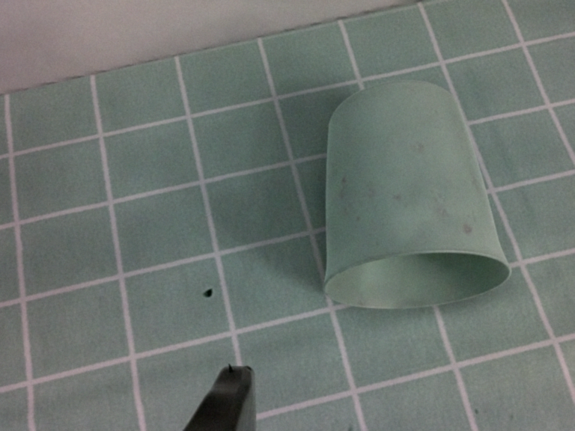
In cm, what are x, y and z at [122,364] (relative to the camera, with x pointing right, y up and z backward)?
(-7.6, -6.9, -25.9)

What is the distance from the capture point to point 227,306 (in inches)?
10.55

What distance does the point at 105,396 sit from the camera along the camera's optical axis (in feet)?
0.829

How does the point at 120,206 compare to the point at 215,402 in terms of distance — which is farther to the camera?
the point at 120,206

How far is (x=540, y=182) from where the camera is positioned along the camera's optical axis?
0.940 feet

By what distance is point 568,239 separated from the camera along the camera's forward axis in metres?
0.276

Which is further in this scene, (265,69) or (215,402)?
(265,69)

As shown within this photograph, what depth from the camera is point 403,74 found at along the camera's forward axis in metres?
0.310

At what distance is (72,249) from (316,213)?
0.122 meters

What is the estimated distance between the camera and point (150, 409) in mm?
252

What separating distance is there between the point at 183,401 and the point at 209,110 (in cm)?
14.9

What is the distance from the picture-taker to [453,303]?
0.266 metres

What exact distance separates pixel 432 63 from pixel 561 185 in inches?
3.70

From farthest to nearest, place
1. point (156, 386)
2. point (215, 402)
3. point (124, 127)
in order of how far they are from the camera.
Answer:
1. point (124, 127)
2. point (156, 386)
3. point (215, 402)

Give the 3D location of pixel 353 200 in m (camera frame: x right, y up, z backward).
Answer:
(0.026, 0.006, -0.221)

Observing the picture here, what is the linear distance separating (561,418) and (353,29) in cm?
22.3

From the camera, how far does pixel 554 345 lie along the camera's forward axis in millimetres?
257

